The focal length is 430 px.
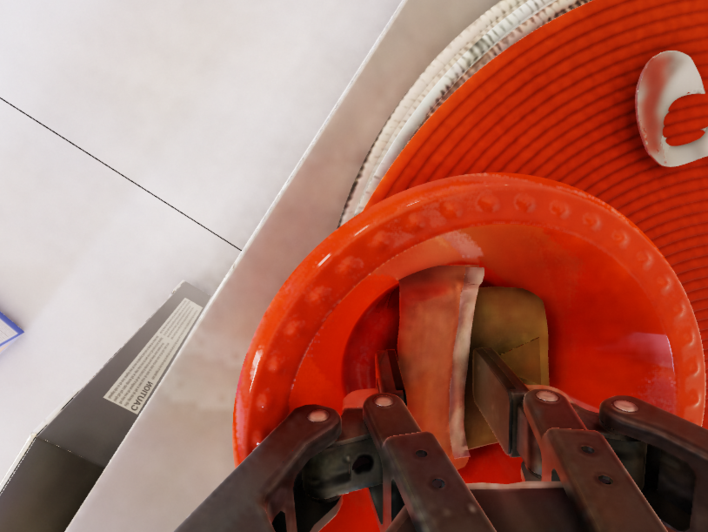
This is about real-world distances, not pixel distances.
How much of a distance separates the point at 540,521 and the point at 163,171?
445mm

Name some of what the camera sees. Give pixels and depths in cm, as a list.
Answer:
- silver spoon [653, 90]: 15.8 cm

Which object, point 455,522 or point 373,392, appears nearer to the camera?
point 455,522

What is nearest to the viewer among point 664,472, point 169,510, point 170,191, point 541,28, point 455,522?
point 455,522

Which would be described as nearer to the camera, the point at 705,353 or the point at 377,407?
the point at 377,407

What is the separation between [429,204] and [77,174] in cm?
43.4

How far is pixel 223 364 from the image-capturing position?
17.4 cm

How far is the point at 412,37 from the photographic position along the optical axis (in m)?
0.162

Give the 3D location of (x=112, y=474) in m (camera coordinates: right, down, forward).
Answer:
(-0.096, 0.083, 0.175)

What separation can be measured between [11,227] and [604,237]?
50.8cm

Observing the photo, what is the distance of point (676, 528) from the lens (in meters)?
0.107

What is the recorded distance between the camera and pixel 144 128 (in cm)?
42.6

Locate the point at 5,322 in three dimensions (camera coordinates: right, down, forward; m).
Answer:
(-0.348, 0.056, 0.430)

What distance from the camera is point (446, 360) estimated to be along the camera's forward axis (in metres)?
0.164

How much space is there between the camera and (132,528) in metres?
0.180

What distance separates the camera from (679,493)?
0.112m

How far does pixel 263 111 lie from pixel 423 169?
0.332 meters

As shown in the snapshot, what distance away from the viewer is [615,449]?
11.5cm
